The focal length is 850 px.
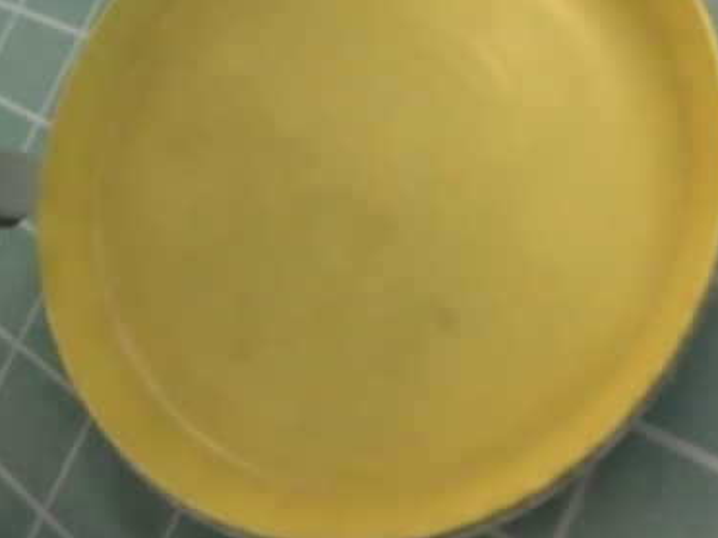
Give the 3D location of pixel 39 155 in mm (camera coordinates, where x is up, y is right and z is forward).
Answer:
(46, -132, 331)

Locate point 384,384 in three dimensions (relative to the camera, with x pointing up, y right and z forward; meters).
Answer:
(-0.028, 0.004, 0.222)

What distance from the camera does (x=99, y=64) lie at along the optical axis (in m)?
0.260

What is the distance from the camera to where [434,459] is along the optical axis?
0.700ft

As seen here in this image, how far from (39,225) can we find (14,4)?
0.165 meters

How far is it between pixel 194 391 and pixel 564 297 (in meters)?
0.103

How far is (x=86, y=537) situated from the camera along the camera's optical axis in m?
0.283

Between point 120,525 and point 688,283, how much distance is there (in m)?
0.189

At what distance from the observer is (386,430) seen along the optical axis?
220 mm

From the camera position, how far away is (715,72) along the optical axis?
186 millimetres

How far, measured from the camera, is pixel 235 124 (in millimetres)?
253

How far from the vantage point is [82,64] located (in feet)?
0.842

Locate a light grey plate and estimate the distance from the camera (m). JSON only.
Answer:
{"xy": [629, 418], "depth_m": 0.186}

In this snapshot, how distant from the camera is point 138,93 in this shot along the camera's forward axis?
0.876 ft

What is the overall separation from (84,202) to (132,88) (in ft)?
0.135

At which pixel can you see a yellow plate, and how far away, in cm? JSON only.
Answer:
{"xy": [399, 88], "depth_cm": 23.4}
